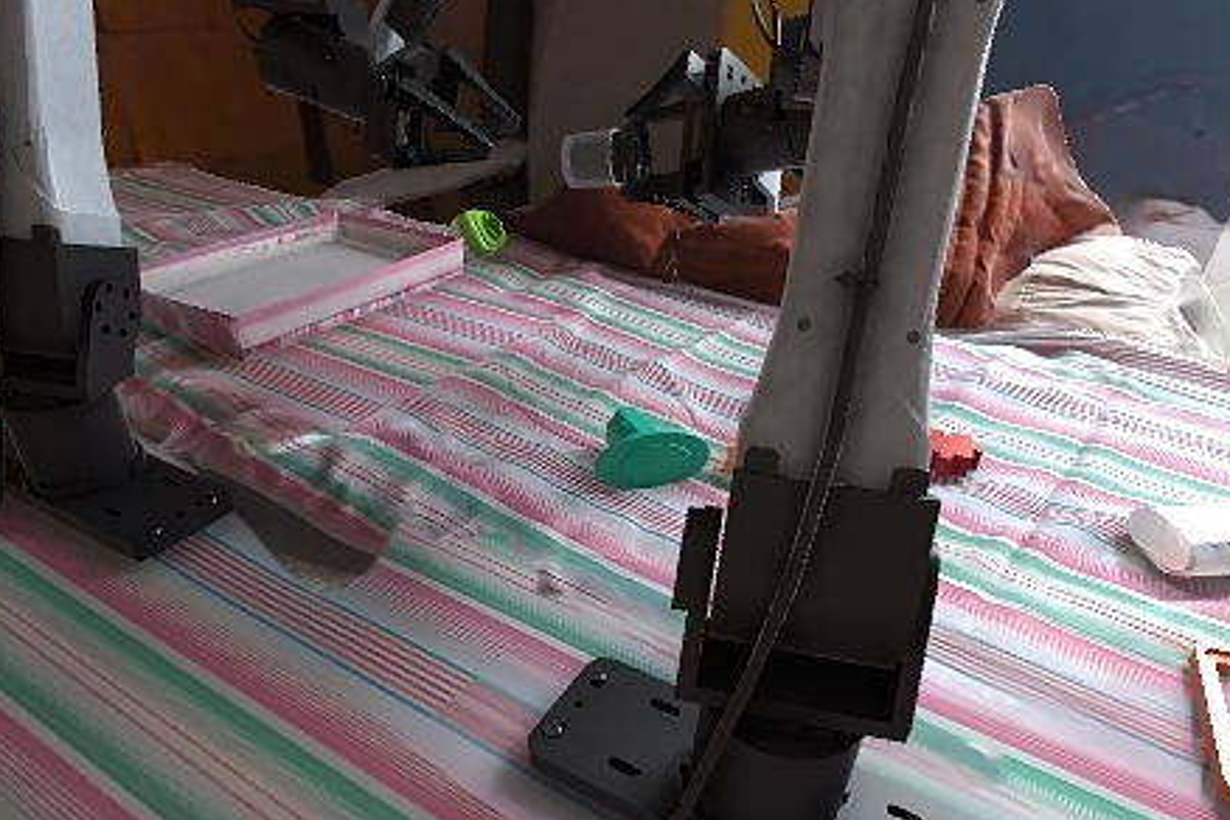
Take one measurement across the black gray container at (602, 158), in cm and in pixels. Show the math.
Physical size ≈ 7.9 cm
Edge pixels: (561, 171), (651, 143)
Size in pixels = √((651 − 561)² + (171 − 143)²) = 94 px
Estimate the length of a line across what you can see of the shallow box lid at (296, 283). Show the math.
Physical size ≈ 32.5 cm
Edge pixels: (151, 325), (457, 237)
Size in pixels = √((457 − 151)² + (325 − 237)²) = 318 px
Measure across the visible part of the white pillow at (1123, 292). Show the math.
Physical size ≈ 21.6 cm
Edge pixels: (1025, 272), (1218, 313)
Size in pixels = √((1218 − 1025)² + (313 − 272)²) = 197 px
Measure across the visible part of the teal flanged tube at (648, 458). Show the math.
Physical size ≈ 6.5 cm
Edge pixels: (607, 440), (692, 477)
Size in pixels = √((692 − 607)² + (477 − 440)²) = 93 px
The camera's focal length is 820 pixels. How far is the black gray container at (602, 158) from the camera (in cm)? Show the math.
Depth = focal length × physical size / size in pixels = 820 × 7.9 / 94 = 68.9 cm
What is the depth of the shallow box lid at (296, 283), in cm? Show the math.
Depth = focal length × physical size / size in pixels = 820 × 32.5 / 318 = 83.8 cm
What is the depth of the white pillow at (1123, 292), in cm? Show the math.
Depth = focal length × physical size / size in pixels = 820 × 21.6 / 197 = 89.9 cm
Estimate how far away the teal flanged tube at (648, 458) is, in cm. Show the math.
Depth = focal length × physical size / size in pixels = 820 × 6.5 / 93 = 57.3 cm
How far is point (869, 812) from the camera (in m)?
0.338
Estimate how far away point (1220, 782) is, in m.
0.368
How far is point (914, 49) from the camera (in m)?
0.236
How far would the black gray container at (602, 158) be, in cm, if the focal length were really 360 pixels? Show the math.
Depth = focal length × physical size / size in pixels = 360 × 7.9 / 94 = 30.3 cm
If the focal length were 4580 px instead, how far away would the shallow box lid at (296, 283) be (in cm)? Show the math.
Depth = focal length × physical size / size in pixels = 4580 × 32.5 / 318 = 468.1 cm
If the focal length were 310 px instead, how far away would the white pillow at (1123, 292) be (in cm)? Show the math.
Depth = focal length × physical size / size in pixels = 310 × 21.6 / 197 = 34.0 cm
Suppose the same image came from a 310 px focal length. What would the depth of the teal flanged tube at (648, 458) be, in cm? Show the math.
Depth = focal length × physical size / size in pixels = 310 × 6.5 / 93 = 21.7 cm
